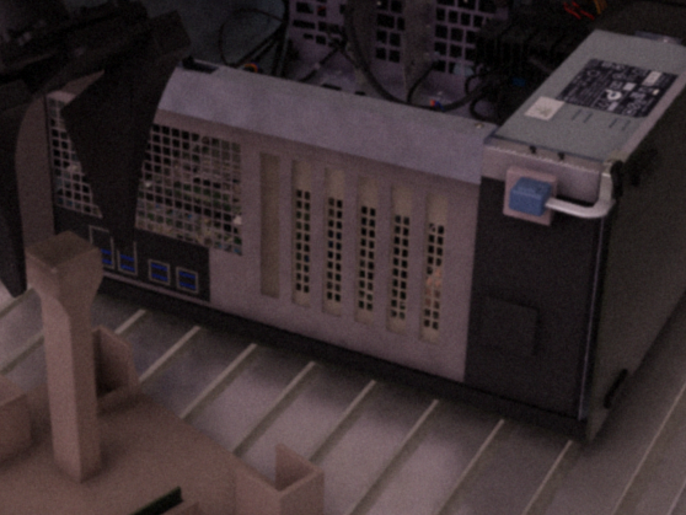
Prompt: When you look at this picture and think about how far things are from the camera, which would you say is nearer, the spot at (476, 428) or the spot at (417, 73)?
Response: the spot at (476, 428)

Prompt: Answer this for the image: the spot at (508, 62) closer to the camera than the spot at (253, 76)?
Response: no

Prompt: From the camera's point of view, is the spot at (225, 424) or the spot at (275, 11) farther away?
Response: the spot at (275, 11)

